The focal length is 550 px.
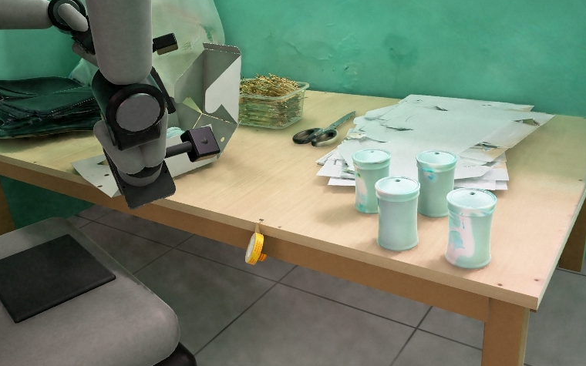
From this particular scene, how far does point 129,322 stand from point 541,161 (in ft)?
2.170

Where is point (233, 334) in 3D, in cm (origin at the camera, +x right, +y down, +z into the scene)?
(-11.0, 27.9, 100.9)

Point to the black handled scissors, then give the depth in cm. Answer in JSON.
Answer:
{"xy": [318, 138], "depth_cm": 101.3}

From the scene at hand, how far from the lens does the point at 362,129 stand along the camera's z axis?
1005mm

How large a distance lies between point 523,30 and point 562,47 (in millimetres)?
76

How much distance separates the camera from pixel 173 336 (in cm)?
77.7

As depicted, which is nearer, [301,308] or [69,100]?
[301,308]

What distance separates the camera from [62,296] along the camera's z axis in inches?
31.57

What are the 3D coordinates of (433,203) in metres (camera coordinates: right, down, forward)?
(0.183, 0.026, 0.714)

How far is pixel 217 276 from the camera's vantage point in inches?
46.89

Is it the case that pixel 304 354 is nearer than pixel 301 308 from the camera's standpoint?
Yes

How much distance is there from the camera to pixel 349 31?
1.248 meters

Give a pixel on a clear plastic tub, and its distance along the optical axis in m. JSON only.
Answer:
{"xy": [270, 113], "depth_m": 1.096}

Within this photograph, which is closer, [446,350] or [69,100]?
[446,350]

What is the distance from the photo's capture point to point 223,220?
78.7 centimetres

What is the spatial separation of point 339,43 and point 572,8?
48.9 centimetres

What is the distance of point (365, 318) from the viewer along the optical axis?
102.1cm

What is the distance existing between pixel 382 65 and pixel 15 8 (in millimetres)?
740

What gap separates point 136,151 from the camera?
65.7 cm
